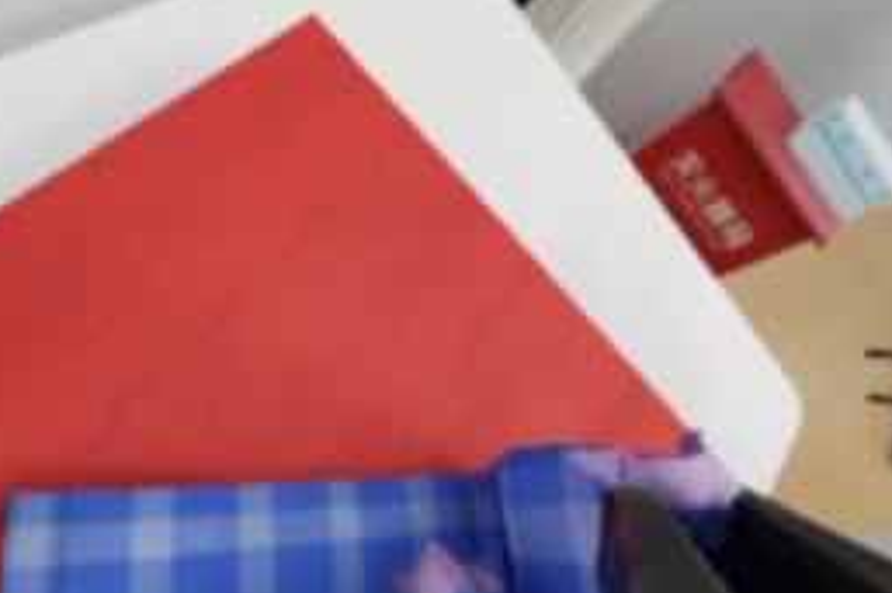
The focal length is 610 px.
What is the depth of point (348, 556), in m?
0.270
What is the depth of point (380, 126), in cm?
34.9
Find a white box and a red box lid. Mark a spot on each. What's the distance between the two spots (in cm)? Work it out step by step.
White box: at (848, 130), depth ~ 104.4 cm
Red box lid: at (754, 105), depth ~ 109.4 cm
Gap in the image plane ~ 14.6 cm
Depth gap = 109.4 - 104.4 = 5.0 cm
Straight-line distance = sqrt(gap in the image plane**2 + depth gap**2) = sqrt(14.6**2 + 5.0**2) = 15.4 cm
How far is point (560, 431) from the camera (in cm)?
35.8
